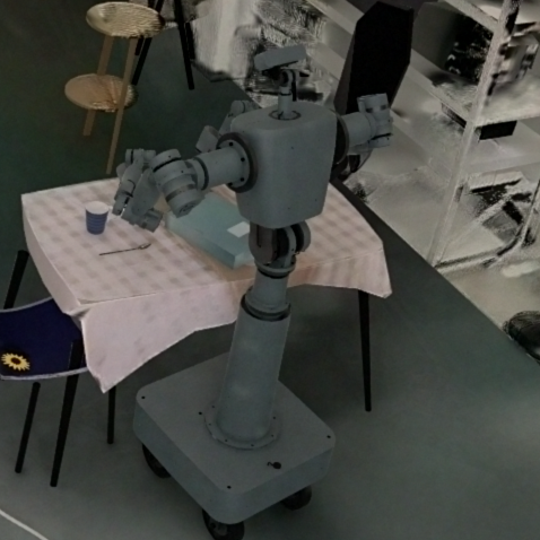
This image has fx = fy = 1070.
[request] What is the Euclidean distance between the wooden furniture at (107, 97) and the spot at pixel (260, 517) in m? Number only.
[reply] 2.45
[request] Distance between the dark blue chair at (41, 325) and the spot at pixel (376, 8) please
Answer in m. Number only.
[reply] 2.14
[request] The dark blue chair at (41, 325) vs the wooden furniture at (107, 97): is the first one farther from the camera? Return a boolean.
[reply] False
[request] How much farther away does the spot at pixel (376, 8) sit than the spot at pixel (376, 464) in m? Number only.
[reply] 0.72
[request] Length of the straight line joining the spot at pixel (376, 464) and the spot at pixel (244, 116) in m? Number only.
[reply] 1.64
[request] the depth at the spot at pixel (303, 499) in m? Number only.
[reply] 3.65
